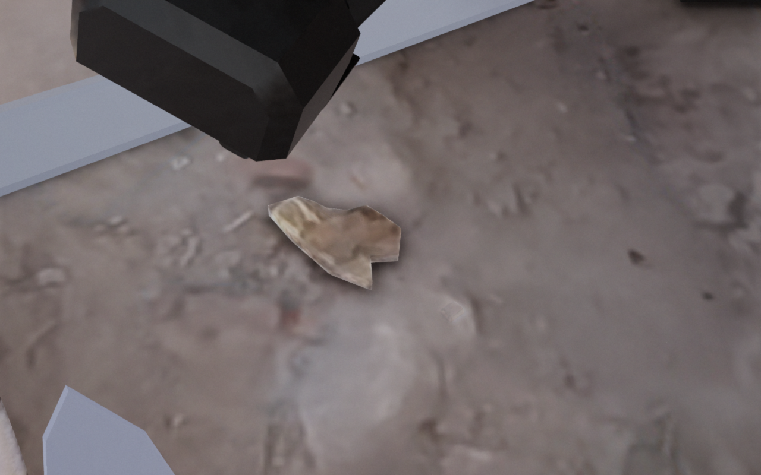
the irregular brown fragment at (332,231) length estimate = 4.9 cm
the irregular brown fragment at (332,231) depth estimate = 40.5 cm
